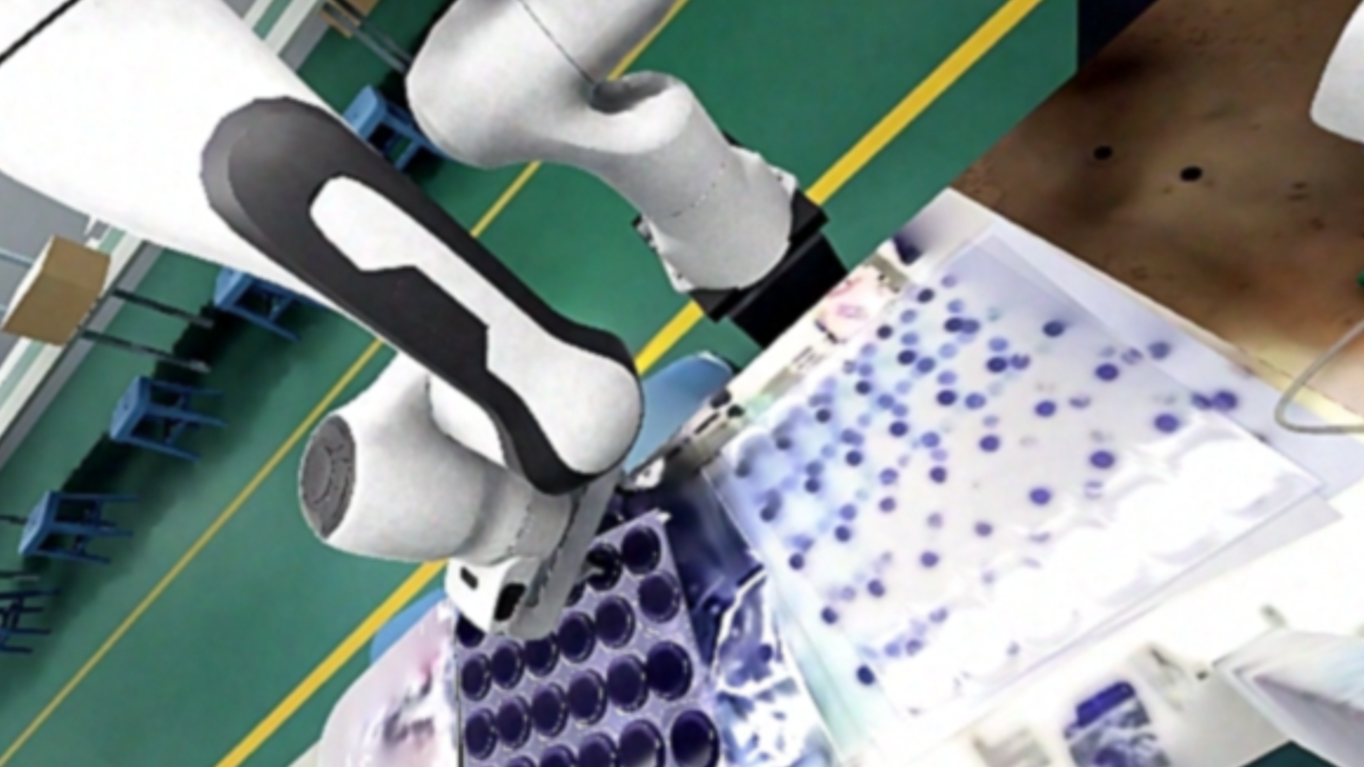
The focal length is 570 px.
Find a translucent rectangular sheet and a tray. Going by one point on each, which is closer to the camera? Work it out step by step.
Translucent rectangular sheet: pixel (948, 551), depth ≈ 45.7 cm
Tray: pixel (666, 716), depth ≈ 51.6 cm
Comparison: 45.7 < 51.6
Closer to the camera: translucent rectangular sheet
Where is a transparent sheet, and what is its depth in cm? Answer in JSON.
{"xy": [1120, 314], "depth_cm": 45.1}
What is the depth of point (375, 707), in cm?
69.3
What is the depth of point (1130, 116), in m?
0.498
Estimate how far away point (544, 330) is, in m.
0.291
